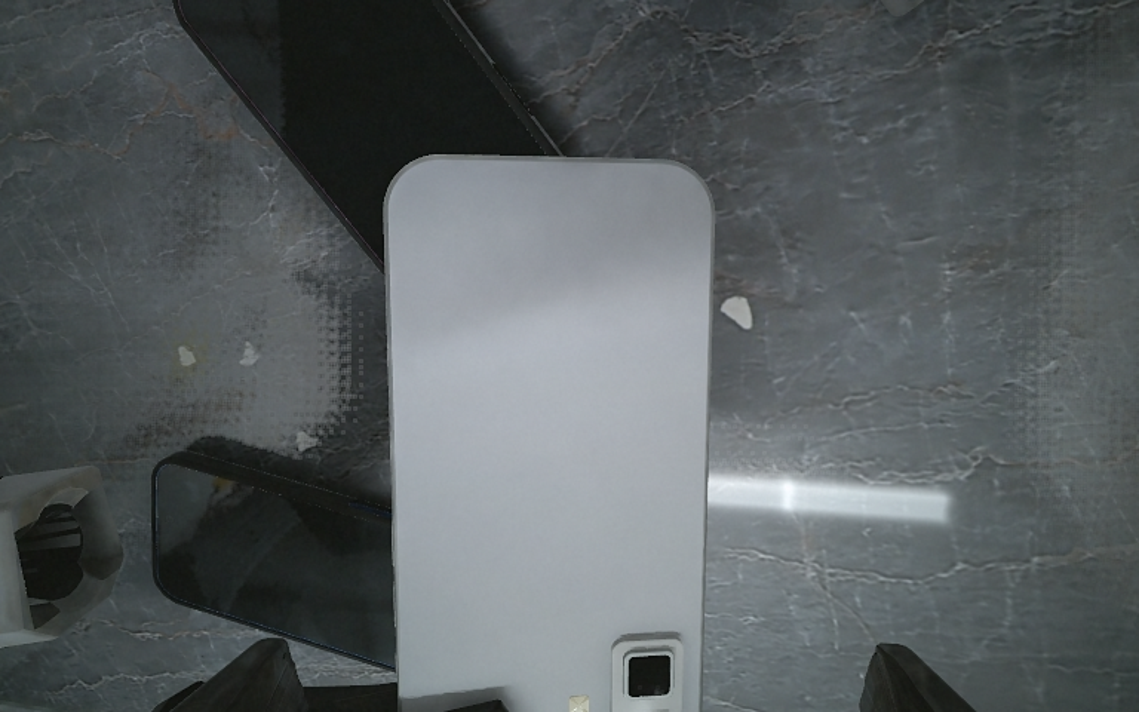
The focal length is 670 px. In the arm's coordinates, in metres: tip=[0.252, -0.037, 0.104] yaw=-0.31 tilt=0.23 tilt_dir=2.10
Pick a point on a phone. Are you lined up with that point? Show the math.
Phone: pixel (564, 301)
Where the gripper would land: (620, 491)
Gap right in the image ≈ -0.014 m
Gap up in the image ≈ 0.042 m
Image right, in the arm's axes = (cos(yaw), sin(yaw)) = (cos(-0.31), sin(-0.31)) = (0.952, -0.305)
Image up, in the arm's axes = (-sin(yaw), cos(yaw)) = (0.305, 0.952)
Move = gap right * image right + gap up * image up = -0.014 * (0.952, -0.305) + 0.042 * (0.305, 0.952) = (-0.001, 0.044) m
Goal = tip + move = (0.252, -0.037) + (-0.001, 0.044) = (0.251, 0.007) m
Length of the move = sqrt((-0.001)^2 + 0.044^2) = 0.044 m
Lined up (within 0.02 m)? 0.044 >= 0.02, so no
